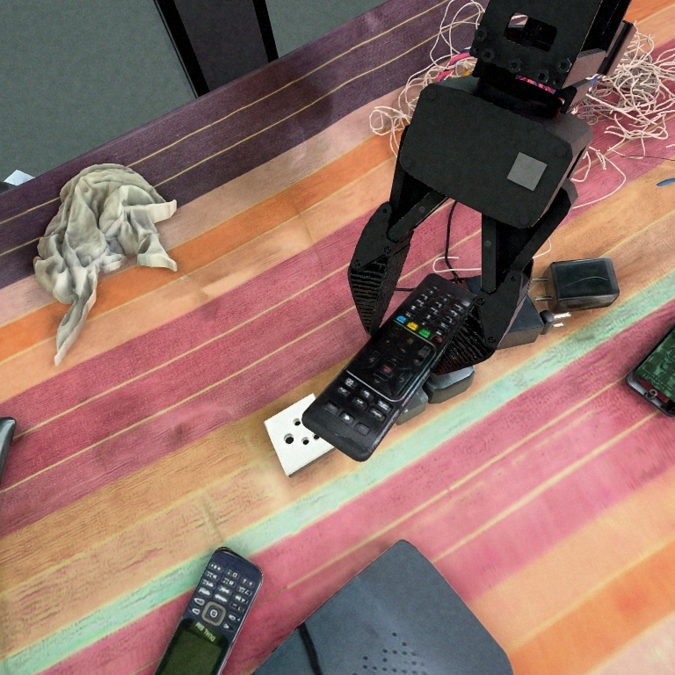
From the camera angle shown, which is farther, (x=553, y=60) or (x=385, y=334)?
(x=385, y=334)

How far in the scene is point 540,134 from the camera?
0.24 metres

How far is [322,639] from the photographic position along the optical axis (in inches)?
14.82

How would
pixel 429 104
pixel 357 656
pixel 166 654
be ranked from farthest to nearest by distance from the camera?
pixel 166 654 → pixel 357 656 → pixel 429 104

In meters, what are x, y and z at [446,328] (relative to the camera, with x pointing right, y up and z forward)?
(0.079, 0.007, 0.386)

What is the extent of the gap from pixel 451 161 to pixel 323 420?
160 mm

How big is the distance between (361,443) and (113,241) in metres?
0.38

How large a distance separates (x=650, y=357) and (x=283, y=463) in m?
0.32

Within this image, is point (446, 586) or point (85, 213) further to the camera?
point (85, 213)

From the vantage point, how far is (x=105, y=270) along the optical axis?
54.9 centimetres

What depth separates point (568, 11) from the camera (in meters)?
0.20

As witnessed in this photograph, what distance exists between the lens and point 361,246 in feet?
1.10

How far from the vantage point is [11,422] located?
0.49 metres

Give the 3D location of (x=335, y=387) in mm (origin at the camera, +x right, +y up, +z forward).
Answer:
(-1, -31, 336)

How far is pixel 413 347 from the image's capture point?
1.208 feet

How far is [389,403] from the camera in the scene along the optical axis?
1.091ft

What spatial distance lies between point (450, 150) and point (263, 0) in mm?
649
